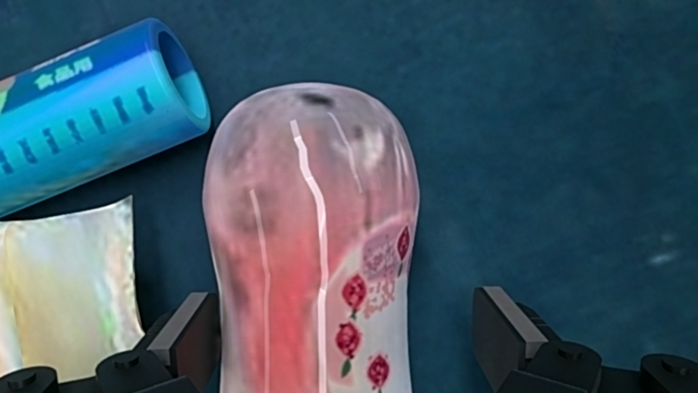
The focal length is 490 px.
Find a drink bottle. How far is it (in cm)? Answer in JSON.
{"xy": [304, 210], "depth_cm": 12.6}
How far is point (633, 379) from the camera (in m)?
0.101
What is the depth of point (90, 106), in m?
0.162
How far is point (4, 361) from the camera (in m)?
0.130
